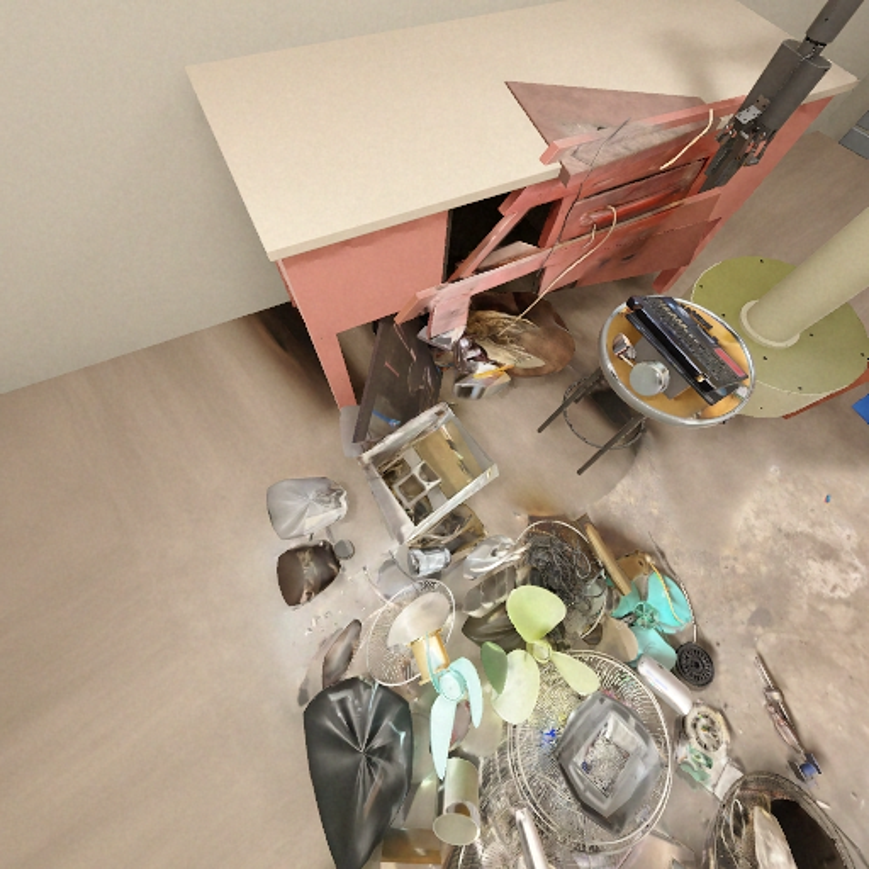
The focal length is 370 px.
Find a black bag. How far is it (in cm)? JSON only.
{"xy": [350, 718], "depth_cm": 96.9}
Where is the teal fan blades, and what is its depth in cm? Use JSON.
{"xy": [664, 599], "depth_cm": 119.4}
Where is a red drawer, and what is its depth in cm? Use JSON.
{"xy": [639, 190], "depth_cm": 102.1}
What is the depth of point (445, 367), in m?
1.425
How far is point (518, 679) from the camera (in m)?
0.993
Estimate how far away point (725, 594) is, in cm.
123.7
